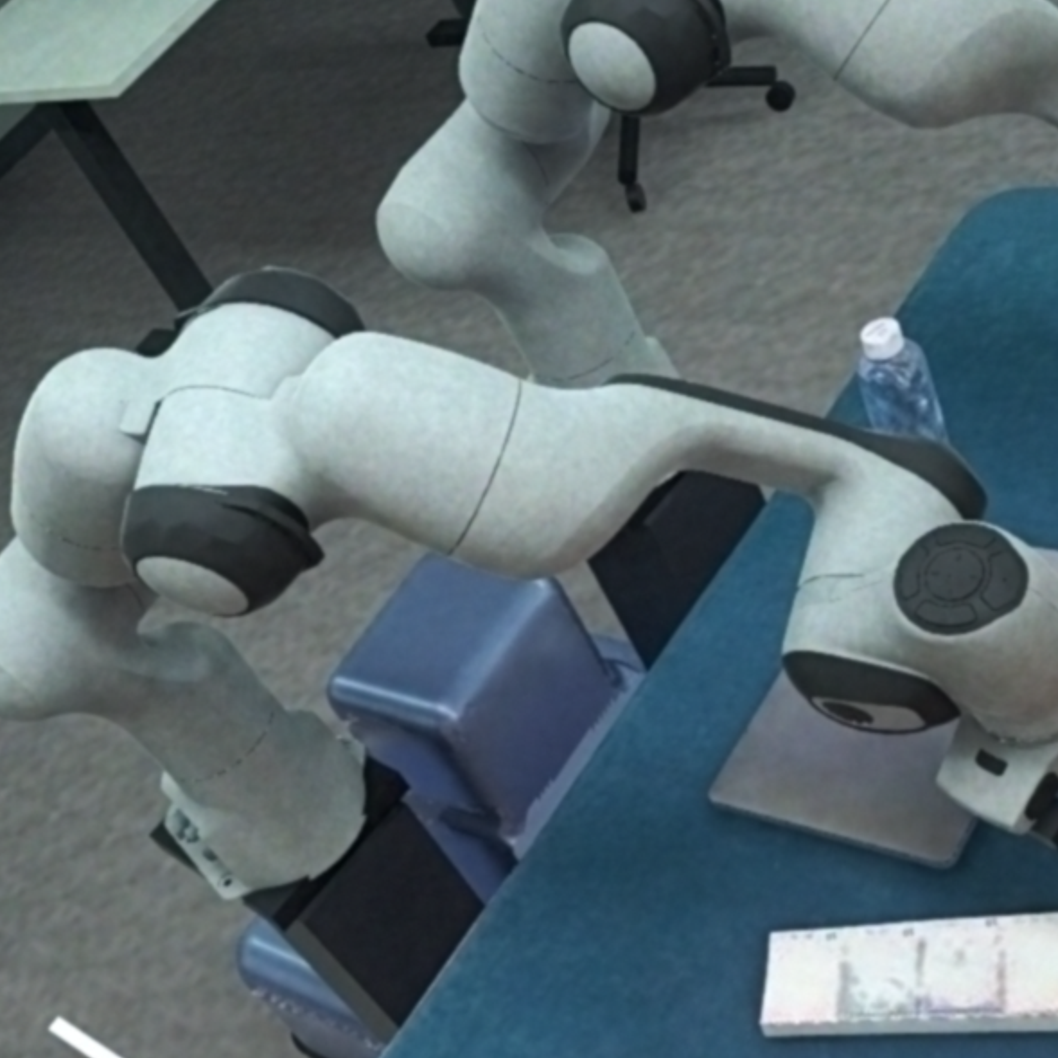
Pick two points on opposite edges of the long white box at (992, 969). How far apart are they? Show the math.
Actual size ≈ 7.9 cm
Endpoints: (992, 916), (994, 1031)
Size in pixels = √((994 - 992)² + (1031 - 916)²) = 115 px
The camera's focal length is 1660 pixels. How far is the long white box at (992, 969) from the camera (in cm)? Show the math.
Depth = focal length · actual size / size in pixels = 1660 · 7.9 / 115 = 114.0 cm
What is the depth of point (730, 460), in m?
0.997
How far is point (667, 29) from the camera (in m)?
1.054
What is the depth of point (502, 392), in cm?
91.0
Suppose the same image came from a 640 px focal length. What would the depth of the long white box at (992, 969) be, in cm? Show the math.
Depth = focal length · actual size / size in pixels = 640 · 7.9 / 115 = 44.0 cm
